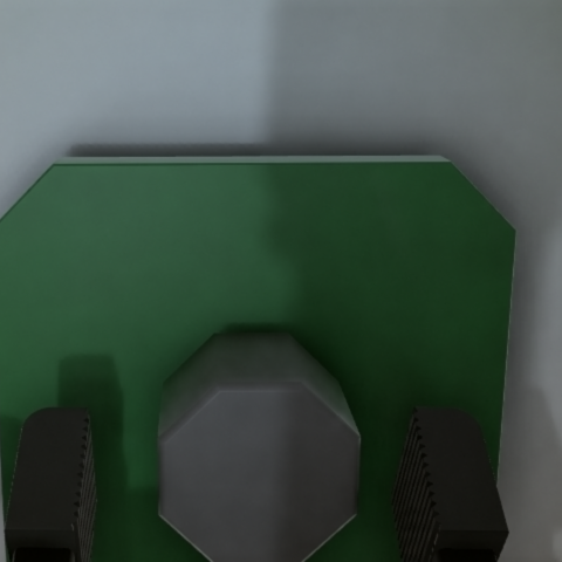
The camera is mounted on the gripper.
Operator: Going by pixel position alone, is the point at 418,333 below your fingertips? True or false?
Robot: false
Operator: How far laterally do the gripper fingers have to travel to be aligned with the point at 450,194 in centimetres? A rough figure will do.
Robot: 3 cm right
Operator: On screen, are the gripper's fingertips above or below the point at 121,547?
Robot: above
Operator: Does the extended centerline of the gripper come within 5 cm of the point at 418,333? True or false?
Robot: true
